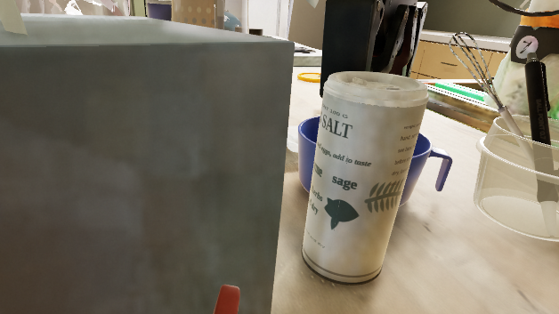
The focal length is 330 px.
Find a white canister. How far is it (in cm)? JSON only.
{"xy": [362, 184], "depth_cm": 16.0}
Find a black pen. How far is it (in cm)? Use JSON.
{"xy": [539, 126], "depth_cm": 25.3}
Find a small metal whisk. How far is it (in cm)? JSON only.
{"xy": [509, 120], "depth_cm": 26.1}
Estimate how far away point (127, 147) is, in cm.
6.7
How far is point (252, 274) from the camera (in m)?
0.11
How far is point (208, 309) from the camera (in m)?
0.10
